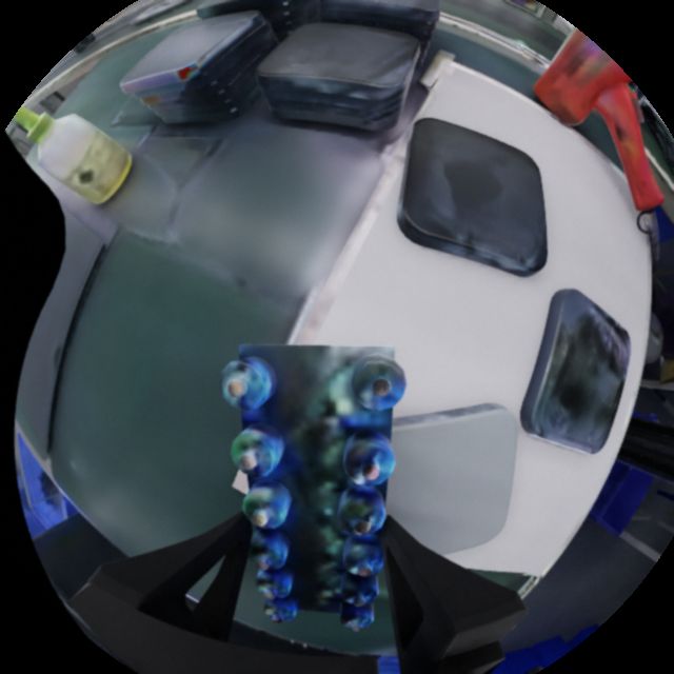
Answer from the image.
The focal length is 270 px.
Q: fingertips to the dark rounded-square case @ <223, 65>, forward component along the gripper's axis only? Answer in a sentence.
A: The remaining forward travel before the fingers are even with the dark rounded-square case @ <223, 65> is 0.051 metres.
Q: Does the hand have to go higher or lower in its camera image to point at the dark cover @ <502, 186>? Answer in a sentence.
A: To face the dark cover @ <502, 186> head-on, the arm should shift in its camera frame up.
Q: Along the gripper's pointing direction, how far is the fingertip plane from the dark cover @ <502, 186>? Answer in a sentence.
A: Along where the gripper points, the separation between its tips and the dark cover @ <502, 186> is 0.069 metres.
Q: How big a vertical shift, in the gripper frame, aims the gripper at the dark rounded-square case @ <223, 65>? Answer in a sentence.
A: In the tool frame, the dark rounded-square case @ <223, 65>'s up/down displacement from the approach line is 0.299 metres up.
Q: left or right for the dark rounded-square case @ <223, 65>
Answer in a sentence.
A: The side of the gripper that the dark rounded-square case @ <223, 65> is on is the left.
Q: Does the dark cover @ <502, 186> lie left or right of the jaws? Answer in a sentence.
A: The side of the gripper that the dark cover @ <502, 186> is on is the right.
